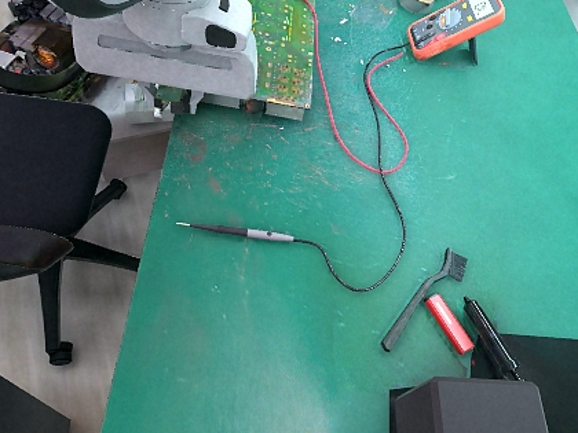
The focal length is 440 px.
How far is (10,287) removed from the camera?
1.218m

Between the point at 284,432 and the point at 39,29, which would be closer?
the point at 284,432

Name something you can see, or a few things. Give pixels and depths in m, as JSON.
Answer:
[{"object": "multimeter probe", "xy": [211, 228], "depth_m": 0.522}, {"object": "orange multimeter", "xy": [460, 29], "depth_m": 0.735}]

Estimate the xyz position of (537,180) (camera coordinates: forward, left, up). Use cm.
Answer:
(65.9, -38.0, 5.4)

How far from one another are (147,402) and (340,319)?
0.695 ft

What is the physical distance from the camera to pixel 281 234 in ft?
1.740

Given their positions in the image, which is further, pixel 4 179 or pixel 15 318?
pixel 15 318

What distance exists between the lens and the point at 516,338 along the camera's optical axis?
49.9cm

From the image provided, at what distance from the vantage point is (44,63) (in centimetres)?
126.2

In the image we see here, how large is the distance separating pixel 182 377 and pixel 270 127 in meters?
0.359

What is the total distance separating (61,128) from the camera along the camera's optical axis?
0.952 metres

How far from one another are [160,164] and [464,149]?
3.472 ft

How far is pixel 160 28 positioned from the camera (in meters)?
0.467

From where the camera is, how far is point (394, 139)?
2.175 feet

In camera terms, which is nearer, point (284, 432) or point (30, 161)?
point (284, 432)

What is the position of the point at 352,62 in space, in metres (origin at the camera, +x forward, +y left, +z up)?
(0.750, -0.108, 0.251)

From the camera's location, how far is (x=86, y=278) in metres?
1.260

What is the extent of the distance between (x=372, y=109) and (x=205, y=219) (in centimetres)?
32.2
